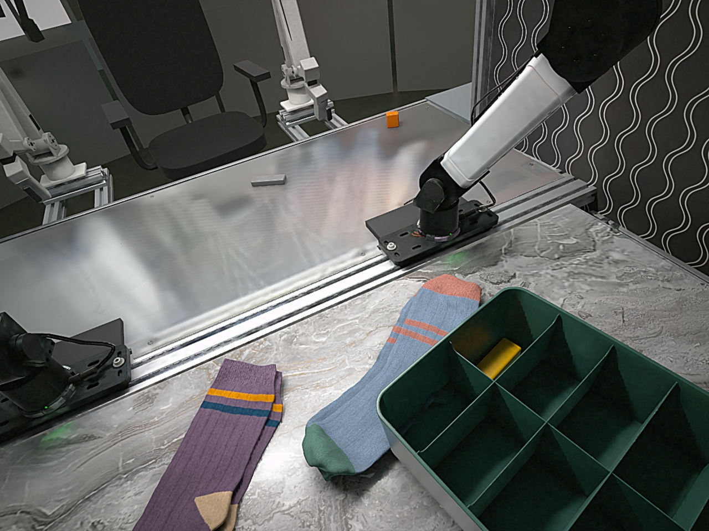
Who's closer to the camera, pixel (689, 264) or the purple sock at (183, 498)? Answer in JSON.
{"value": "purple sock at (183, 498)"}

Pixel (408, 475) or pixel (440, 268): which one is nearer the camera? Answer in JSON.
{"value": "pixel (408, 475)"}

From where this photo was taken, how far away is pixel (445, 274)? In m, please. Answer in JSON.
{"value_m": 0.623}

Which object, pixel (623, 19) or pixel (639, 269), has more distance to the camera? Answer in JSON.
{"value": "pixel (639, 269)"}

